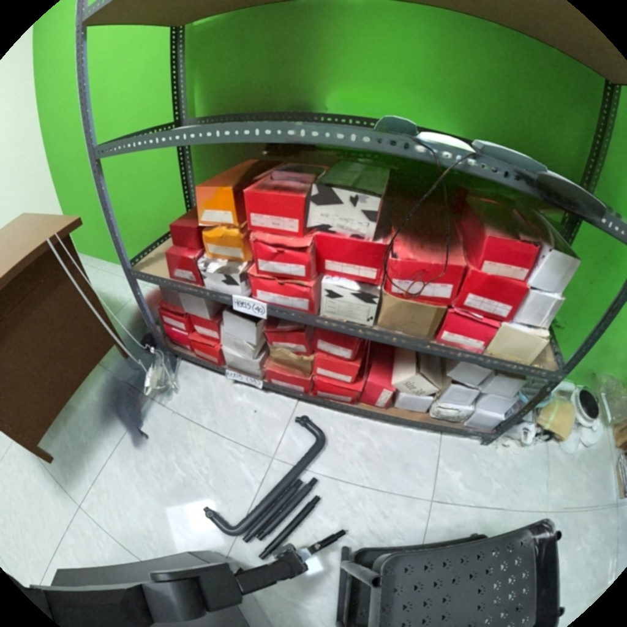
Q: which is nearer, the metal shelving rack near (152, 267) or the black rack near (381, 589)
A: the black rack
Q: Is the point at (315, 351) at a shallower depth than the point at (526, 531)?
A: no
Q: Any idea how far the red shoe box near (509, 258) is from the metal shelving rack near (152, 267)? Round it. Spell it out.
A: one hundred ten centimetres
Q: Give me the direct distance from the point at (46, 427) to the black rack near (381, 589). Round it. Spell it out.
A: one hundred twenty-eight centimetres
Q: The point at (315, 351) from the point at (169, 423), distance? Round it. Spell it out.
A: sixty-seven centimetres
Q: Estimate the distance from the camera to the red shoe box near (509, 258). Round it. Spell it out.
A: fifty centimetres
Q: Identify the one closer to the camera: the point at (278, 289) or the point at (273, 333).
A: the point at (278, 289)
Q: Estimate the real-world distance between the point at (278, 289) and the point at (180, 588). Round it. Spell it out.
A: seventy-two centimetres
